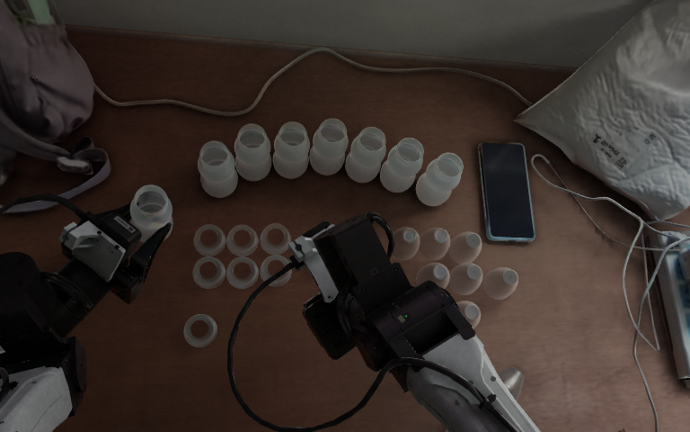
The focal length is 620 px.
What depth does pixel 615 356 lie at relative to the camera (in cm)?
89.3

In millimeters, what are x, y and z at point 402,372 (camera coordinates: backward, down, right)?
(-498, 125, 46)

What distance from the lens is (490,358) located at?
0.871 meters

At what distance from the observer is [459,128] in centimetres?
98.0

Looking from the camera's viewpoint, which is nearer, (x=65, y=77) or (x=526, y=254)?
(x=65, y=77)

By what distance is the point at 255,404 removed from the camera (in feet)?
2.678

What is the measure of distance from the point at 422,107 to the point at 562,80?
249 millimetres

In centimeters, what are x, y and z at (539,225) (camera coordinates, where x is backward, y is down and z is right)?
(-94.4, 1.4, 29.6)

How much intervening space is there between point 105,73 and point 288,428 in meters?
0.632

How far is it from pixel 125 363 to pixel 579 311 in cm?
63.9

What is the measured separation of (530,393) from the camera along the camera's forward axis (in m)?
0.862

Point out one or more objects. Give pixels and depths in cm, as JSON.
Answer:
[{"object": "white bottle", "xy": [373, 148], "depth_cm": 91.2}, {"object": "backpack", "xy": [28, 76], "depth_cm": 79.6}, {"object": "tangled white cable", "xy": [641, 227], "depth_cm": 88.9}, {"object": "collar ring", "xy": [255, 271], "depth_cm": 85.3}]

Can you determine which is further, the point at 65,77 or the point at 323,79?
the point at 323,79

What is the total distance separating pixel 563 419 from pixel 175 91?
0.735m

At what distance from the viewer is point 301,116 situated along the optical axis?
955 mm

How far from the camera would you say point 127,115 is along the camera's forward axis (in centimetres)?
92.2

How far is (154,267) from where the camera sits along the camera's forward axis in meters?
0.857

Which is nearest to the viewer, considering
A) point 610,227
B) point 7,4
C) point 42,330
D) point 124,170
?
point 42,330
